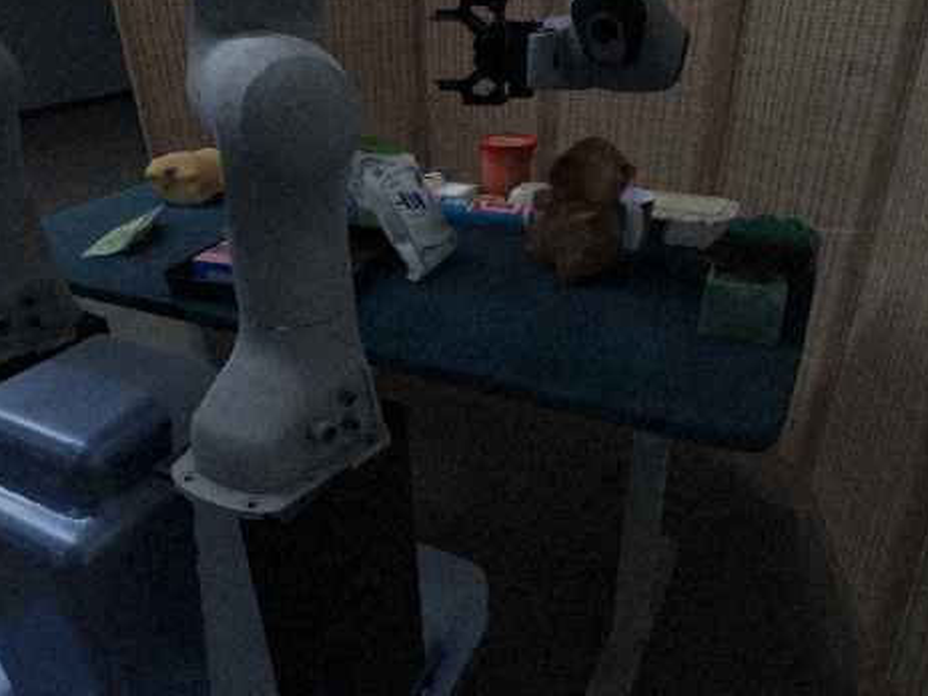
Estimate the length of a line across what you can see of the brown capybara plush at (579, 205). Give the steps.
Real size ≈ 20.5 cm
Opposite edges: (562, 276), (596, 136)
Size in the image = sqrt((596 - 562)^2 + (276 - 136)^2) = 144 px
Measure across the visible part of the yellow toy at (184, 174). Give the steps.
Real size ≈ 10.1 cm
Opposite edges: (181, 152), (188, 204)
Size in the image = sqrt((188 - 181)^2 + (204 - 152)^2) = 52 px
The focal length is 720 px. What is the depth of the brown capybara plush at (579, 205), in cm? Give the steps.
Distance from the camera = focal length * real size / size in the image = 720 * 20.5 / 144 = 102.5 cm
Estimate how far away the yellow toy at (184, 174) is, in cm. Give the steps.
Distance from the camera = focal length * real size / size in the image = 720 * 10.1 / 52 = 139.8 cm
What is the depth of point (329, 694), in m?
0.88
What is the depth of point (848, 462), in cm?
144.1
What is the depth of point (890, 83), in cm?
132.6
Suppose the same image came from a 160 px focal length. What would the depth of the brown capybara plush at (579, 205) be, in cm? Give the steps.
Distance from the camera = focal length * real size / size in the image = 160 * 20.5 / 144 = 22.8 cm
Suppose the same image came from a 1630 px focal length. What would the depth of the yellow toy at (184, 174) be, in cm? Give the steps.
Distance from the camera = focal length * real size / size in the image = 1630 * 10.1 / 52 = 316.6 cm
